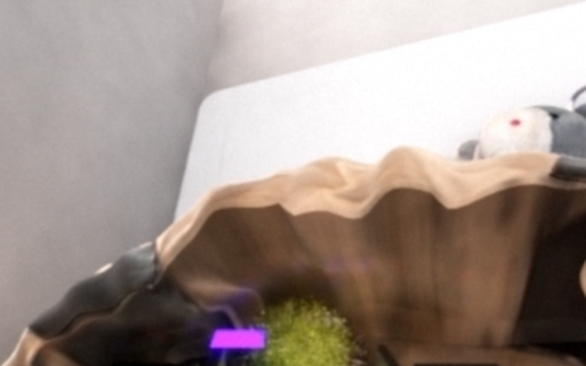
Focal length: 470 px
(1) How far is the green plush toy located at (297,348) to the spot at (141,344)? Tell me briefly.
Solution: roughly 0.056 m
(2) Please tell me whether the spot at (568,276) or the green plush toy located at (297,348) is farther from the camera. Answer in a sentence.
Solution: The green plush toy located at (297,348) is further.
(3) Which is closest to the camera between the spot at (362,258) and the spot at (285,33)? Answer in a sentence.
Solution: The spot at (362,258) is in front.
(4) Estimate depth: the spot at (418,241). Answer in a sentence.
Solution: I'd estimate 0.120 m.
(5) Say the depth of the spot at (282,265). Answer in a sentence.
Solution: I'd say 0.149 m.
